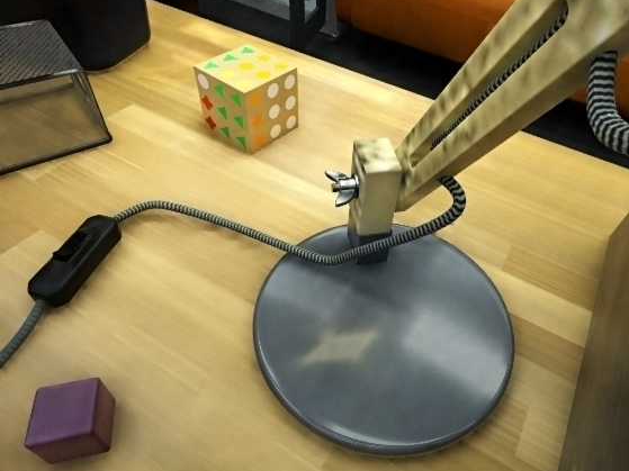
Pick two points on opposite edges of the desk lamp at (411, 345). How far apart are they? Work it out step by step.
True size ≈ 14.2 cm
Opposite edges: (258, 365), (513, 333)
Size in the image = √((513 - 258)² + (365 - 333)²) = 257 px
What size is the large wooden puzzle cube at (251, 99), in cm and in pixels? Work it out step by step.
True size ≈ 8.6 cm
Opposite edges: (241, 46), (261, 149)
Size in the image = √((261 - 241)² + (149 - 46)²) = 105 px
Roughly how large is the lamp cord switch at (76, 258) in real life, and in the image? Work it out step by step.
True size ≈ 6.2 cm
Opposite edges: (42, 300), (111, 217)
Size in the image = √((111 - 42)² + (300 - 217)²) = 108 px
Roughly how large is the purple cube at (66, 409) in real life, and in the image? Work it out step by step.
True size ≈ 3.4 cm
Opposite edges: (62, 383), (76, 458)
Size in the image = √((76 - 62)² + (458 - 383)²) = 76 px
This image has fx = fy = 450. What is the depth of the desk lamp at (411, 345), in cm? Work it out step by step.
Distance from the camera = focal length × true size / size in the image = 450 × 14.2 / 257 = 24.9 cm
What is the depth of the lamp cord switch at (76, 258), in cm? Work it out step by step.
Distance from the camera = focal length × true size / size in the image = 450 × 6.2 / 108 = 25.8 cm
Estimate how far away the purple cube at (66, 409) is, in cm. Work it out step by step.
Distance from the camera = focal length × true size / size in the image = 450 × 3.4 / 76 = 20.1 cm
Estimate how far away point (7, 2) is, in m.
0.378
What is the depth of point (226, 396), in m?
0.226
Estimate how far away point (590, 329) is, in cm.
26.7
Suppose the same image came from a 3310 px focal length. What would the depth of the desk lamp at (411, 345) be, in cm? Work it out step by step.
Distance from the camera = focal length × true size / size in the image = 3310 × 14.2 / 257 = 182.9 cm
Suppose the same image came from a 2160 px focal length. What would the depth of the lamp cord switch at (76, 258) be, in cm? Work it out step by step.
Distance from the camera = focal length × true size / size in the image = 2160 × 6.2 / 108 = 124.0 cm
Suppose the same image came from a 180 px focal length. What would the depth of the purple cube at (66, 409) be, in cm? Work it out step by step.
Distance from the camera = focal length × true size / size in the image = 180 × 3.4 / 76 = 8.1 cm
